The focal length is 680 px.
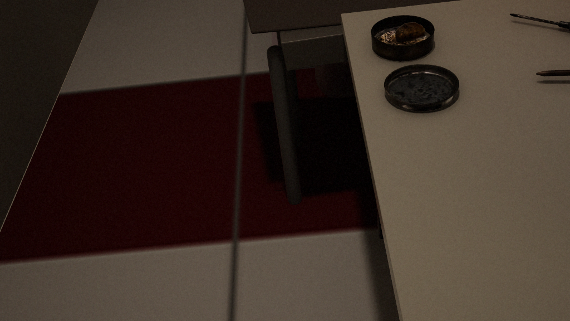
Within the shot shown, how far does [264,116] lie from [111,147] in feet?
0.905

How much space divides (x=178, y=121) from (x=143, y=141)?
3.03 inches

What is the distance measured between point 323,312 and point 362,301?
2.10 inches

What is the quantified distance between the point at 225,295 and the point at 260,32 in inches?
13.73

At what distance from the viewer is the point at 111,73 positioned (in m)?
1.404

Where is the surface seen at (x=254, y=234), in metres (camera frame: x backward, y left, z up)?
(-0.995, 0.045, -0.108)

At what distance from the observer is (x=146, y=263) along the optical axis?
0.974m

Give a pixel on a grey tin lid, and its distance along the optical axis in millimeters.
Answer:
(411,93), 654 millimeters

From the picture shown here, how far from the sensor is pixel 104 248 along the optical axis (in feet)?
3.302

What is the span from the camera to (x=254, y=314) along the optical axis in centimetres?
88.2

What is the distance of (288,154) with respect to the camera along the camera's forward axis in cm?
97.3

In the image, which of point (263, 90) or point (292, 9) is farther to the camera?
point (263, 90)

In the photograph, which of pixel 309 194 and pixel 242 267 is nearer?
pixel 242 267

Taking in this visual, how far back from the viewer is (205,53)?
1.428 metres

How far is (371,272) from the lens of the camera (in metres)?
0.915

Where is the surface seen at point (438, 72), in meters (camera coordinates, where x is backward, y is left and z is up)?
(-0.674, -0.152, 0.087)

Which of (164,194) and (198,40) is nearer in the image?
(164,194)

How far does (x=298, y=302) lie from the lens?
0.889m
